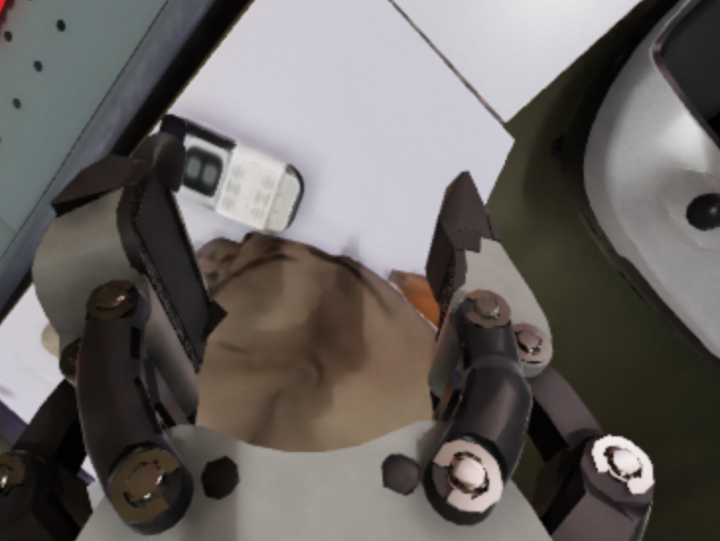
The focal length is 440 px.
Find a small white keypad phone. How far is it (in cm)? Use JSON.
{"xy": [212, 164], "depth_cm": 26.5}
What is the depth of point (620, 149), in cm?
61.4
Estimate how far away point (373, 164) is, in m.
0.258
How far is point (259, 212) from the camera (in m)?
0.269
